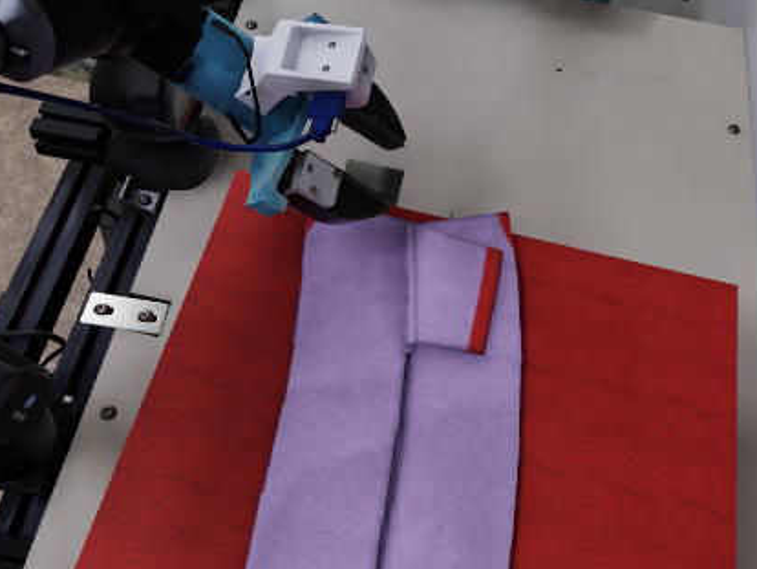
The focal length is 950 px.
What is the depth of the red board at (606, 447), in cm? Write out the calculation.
Actual size ≈ 17.0 cm
Endpoints: (519, 445), (736, 451)
Size in the image = sqrt((736 - 519)^2 + (451 - 445)^2) = 217 px
Distance = focal length * actual size / size in the image = 950 * 17.0 / 217 = 74.4 cm
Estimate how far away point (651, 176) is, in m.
1.019
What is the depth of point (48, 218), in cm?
91.5
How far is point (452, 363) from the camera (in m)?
0.739
